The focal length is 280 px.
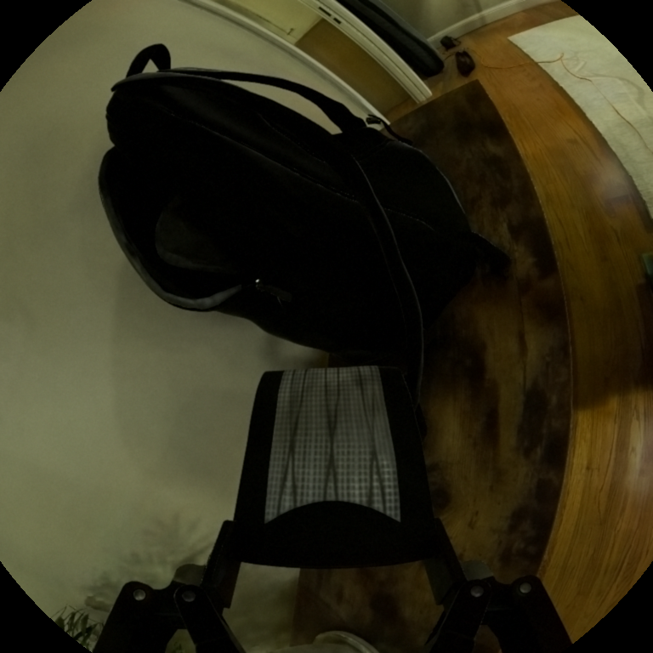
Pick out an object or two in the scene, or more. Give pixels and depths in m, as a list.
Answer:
- black backpack [377,216]: 0.204 m

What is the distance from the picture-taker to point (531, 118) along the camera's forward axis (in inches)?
34.67

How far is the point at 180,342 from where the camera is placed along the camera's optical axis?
325 mm

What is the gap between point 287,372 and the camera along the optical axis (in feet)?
0.53

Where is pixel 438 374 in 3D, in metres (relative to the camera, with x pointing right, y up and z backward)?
(0.130, -0.056, -0.302)

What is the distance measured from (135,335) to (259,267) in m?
0.20

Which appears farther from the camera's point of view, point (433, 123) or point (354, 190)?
point (433, 123)

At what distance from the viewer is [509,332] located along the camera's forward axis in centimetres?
24.8

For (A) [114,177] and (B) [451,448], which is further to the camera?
(B) [451,448]

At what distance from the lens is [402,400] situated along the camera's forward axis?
0.14 m

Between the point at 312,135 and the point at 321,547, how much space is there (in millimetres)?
275

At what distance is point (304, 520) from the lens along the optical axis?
0.312 ft

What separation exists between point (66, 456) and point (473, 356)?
19.29 inches

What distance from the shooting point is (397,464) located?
0.362 ft

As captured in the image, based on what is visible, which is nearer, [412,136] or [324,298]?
[324,298]

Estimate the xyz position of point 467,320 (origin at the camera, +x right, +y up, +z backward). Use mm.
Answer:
(162, 6, -291)

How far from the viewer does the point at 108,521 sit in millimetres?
210

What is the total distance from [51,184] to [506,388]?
1.992 feet
